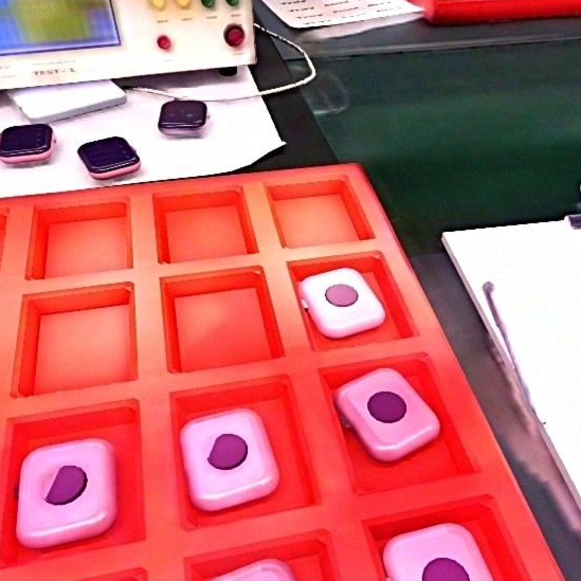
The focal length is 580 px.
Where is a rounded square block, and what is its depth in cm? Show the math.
Location: (74, 508)
Edges: (13, 497), (116, 491)
Apparent span = √((116 - 13)² + (497 - 491)²) = 103 px
True span ≈ 4.1 cm
Depth = focal length · true span / apparent span = 580 · 4.1 / 103 = 23.1 cm
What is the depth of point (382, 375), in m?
0.281
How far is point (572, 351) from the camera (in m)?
0.379
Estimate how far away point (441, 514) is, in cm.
24.0
